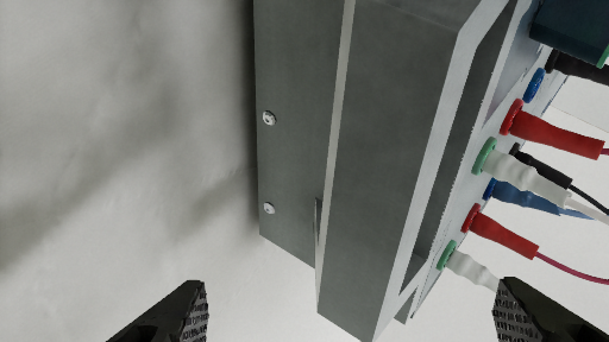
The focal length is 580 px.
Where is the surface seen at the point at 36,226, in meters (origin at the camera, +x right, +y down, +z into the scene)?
(-0.069, 0.014, 0.151)

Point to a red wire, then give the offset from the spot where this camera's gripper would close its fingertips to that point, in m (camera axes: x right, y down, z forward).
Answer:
[559, 265], offset (0.091, 0.006, 0.106)

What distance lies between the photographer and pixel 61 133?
5.65 inches

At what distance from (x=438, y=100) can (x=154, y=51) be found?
8.5 cm

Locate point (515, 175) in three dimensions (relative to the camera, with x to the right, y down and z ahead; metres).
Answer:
(0.066, 0.001, 0.182)

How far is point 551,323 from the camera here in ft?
0.355

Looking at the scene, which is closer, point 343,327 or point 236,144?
point 343,327

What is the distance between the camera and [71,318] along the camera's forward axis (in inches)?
7.16

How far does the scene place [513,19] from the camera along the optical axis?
131 millimetres

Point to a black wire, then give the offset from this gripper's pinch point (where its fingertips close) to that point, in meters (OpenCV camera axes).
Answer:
[602,208], offset (0.121, -0.014, 0.133)

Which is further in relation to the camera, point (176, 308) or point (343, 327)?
point (343, 327)

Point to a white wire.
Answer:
[570, 203]

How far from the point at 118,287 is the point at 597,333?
147 millimetres

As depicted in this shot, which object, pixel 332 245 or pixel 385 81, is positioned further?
pixel 332 245

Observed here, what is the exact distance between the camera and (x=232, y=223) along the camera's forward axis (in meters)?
0.247

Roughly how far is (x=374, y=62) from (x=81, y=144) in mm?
83

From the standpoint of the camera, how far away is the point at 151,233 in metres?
0.198

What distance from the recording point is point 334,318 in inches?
7.24

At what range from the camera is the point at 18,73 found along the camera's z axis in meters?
0.125

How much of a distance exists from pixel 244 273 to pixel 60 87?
0.164 metres
